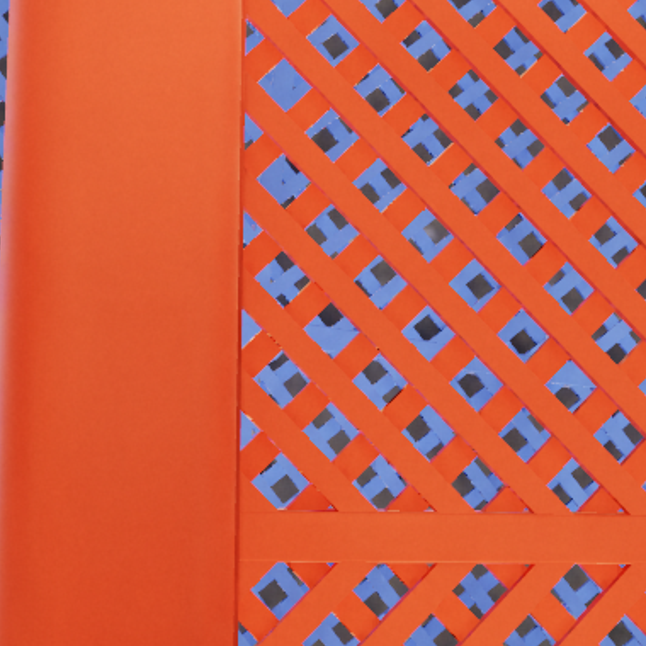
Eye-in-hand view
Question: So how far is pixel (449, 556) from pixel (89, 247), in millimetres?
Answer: 104 millimetres.

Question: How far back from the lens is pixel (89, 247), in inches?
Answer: 3.0 inches.

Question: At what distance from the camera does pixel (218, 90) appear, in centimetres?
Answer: 7.8 centimetres.

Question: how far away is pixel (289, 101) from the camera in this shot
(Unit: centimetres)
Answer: 34.1 centimetres.

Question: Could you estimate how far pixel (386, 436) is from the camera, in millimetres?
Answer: 170 millimetres.

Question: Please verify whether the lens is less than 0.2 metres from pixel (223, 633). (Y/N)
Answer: Y.

